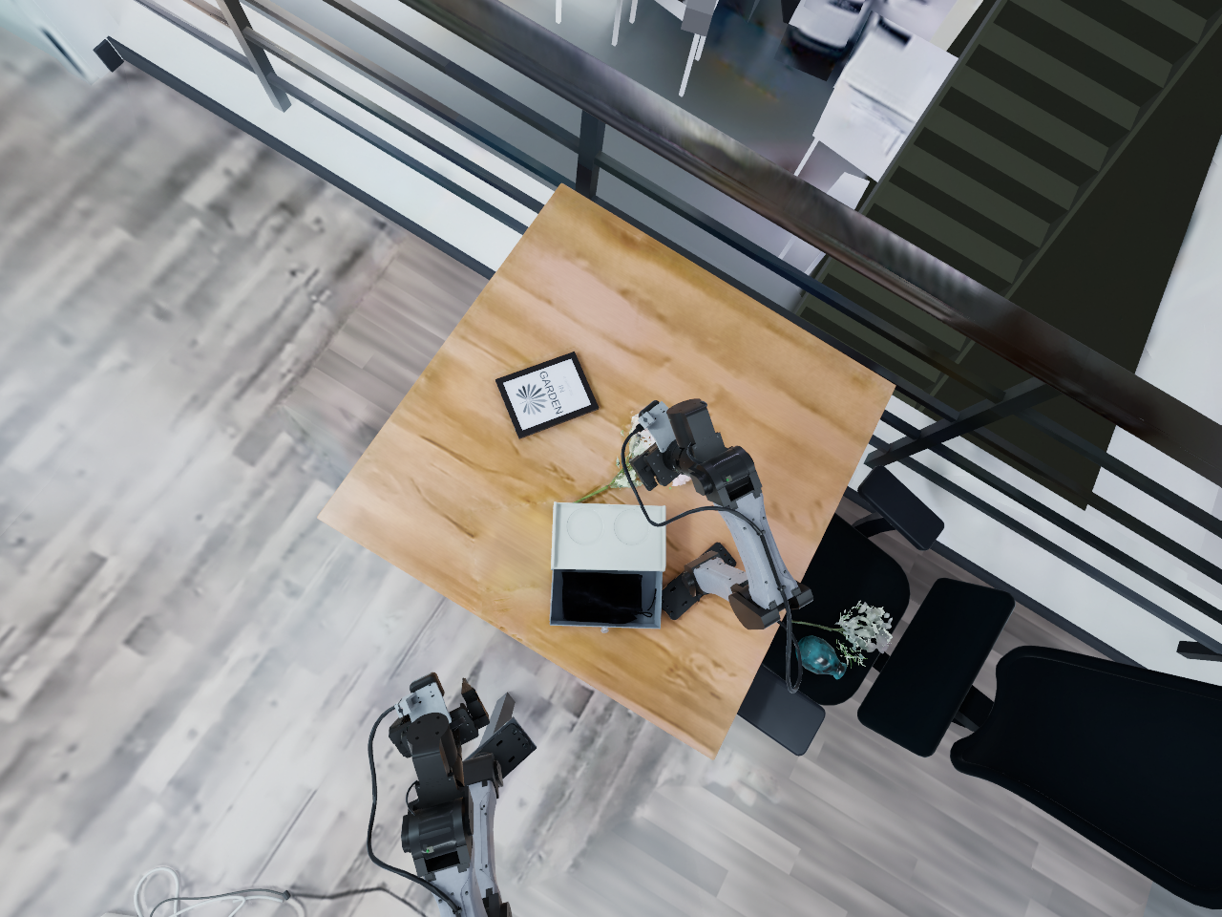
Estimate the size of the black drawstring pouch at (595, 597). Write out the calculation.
True size ≈ 17.0 cm
Edge pixels: (562, 597), (641, 597)
Size in pixels = 641 - 562 = 79 px
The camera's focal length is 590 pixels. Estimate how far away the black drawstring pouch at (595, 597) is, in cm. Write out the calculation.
Depth = focal length * true size / size in pixels = 590 * 17.0 / 79 = 127.0 cm
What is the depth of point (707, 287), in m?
1.504
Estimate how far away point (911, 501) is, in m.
1.563
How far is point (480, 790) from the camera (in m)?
1.046
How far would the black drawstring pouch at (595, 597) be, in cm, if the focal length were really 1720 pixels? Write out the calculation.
Depth = focal length * true size / size in pixels = 1720 * 17.0 / 79 = 370.1 cm
